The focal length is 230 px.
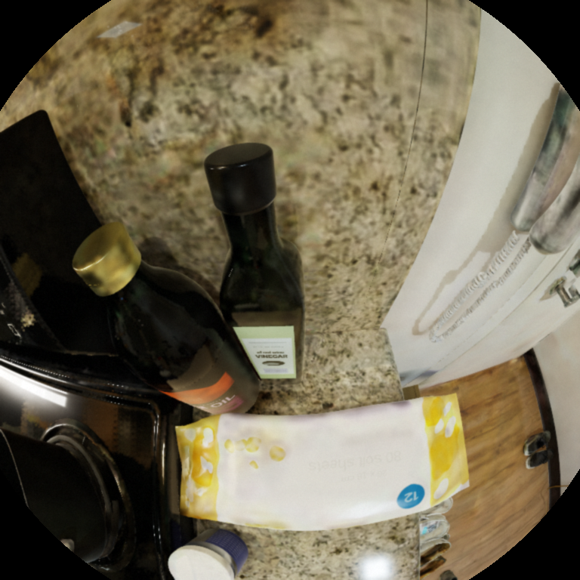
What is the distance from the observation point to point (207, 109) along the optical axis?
4.00 inches

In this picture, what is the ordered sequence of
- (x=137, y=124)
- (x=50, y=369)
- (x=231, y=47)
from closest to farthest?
(x=231, y=47), (x=137, y=124), (x=50, y=369)

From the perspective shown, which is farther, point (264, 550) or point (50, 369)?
point (50, 369)

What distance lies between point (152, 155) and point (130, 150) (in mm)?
18

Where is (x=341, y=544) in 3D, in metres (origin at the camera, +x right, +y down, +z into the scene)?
(0.061, 0.303, 0.154)

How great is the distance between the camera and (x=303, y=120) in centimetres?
11.3

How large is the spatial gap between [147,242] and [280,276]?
0.13 m

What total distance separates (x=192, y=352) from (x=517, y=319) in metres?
0.74

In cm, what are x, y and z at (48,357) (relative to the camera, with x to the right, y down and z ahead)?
(-34.0, 9.5, 19.5)

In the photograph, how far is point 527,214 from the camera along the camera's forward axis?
147 mm

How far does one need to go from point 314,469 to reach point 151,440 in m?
0.18

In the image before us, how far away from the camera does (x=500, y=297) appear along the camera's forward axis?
33.4 centimetres

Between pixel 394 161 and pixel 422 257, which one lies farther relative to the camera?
pixel 422 257

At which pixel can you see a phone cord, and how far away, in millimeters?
(480, 280), 207 millimeters

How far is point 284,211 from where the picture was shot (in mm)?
167

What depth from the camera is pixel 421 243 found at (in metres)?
0.20

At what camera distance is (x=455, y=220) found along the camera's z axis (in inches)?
7.67

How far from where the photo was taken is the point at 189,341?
0.410 ft
